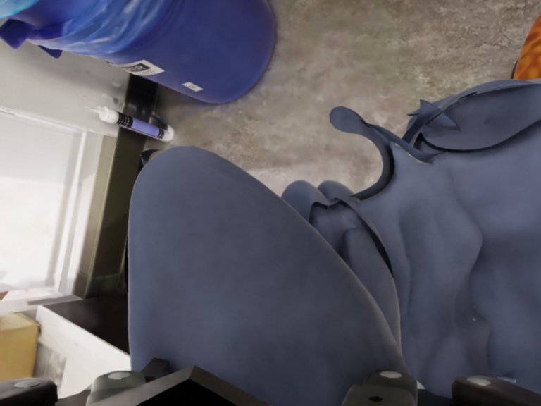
depth separation the spot at (20,41) to the spot at (75,298):
27.0 inches
straight-line distance the spot at (527,197) to the spot at (397,217):
3.1 inches
viewer distance to the spot at (304,11):
56.7 inches
distance camera to the spot at (397,217):
8.1 inches
the spot at (527,197) z-depth:
8.7 inches
estimated depth of the spot at (344,392):
3.7 inches
the spot at (143,257) camera distance:
4.9 inches
